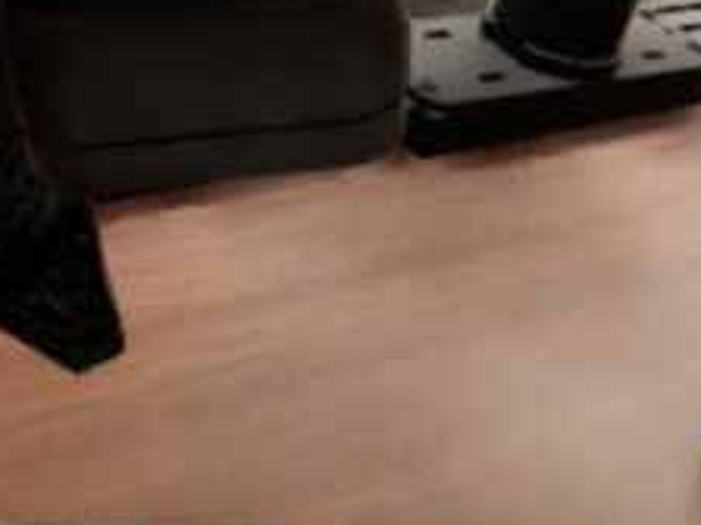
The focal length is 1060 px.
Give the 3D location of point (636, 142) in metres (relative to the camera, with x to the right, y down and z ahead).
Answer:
(0.137, -0.057, 0.519)

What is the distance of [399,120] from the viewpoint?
11.8 cm

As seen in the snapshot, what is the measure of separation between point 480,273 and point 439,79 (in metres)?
0.104

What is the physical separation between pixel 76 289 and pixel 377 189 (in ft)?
0.765

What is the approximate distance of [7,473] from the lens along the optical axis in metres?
0.280

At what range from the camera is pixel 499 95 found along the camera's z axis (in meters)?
0.467

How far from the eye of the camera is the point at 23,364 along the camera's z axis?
31.3 cm

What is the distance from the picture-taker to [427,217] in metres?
0.426

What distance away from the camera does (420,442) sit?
1.064 feet

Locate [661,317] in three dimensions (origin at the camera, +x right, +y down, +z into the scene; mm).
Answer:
(119, 21, 407)

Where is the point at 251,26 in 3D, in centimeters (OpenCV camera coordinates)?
(-1.0, -2.3, 10.6)

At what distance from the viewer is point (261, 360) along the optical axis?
1.108 feet

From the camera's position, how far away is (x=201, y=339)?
1.114ft

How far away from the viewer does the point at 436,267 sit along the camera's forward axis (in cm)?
40.0
